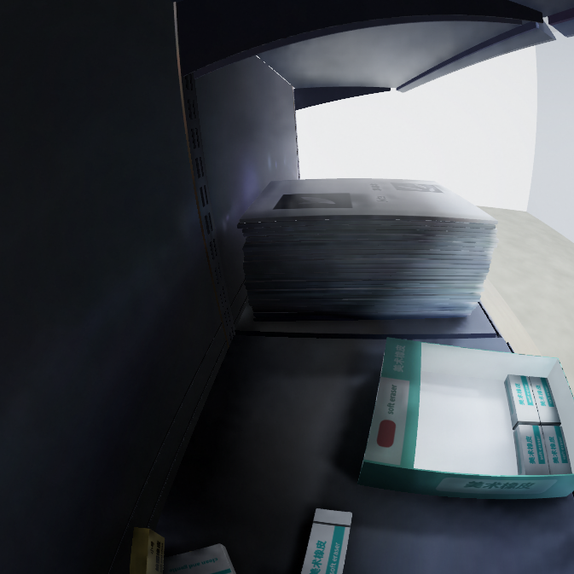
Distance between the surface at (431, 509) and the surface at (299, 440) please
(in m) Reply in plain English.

I'd say 0.106m.

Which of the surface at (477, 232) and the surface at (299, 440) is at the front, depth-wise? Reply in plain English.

I'd say the surface at (299, 440).

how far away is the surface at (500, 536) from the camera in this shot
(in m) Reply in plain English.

Depth: 0.108m.

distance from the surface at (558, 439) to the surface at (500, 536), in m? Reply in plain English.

Somewhere around 0.087m.

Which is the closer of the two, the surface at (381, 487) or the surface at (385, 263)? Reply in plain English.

The surface at (381, 487) is closer.

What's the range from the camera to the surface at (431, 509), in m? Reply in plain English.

The surface at (431, 509) sits about 0.139m away.

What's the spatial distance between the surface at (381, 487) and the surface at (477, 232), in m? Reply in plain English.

Around 0.229m, point to point.

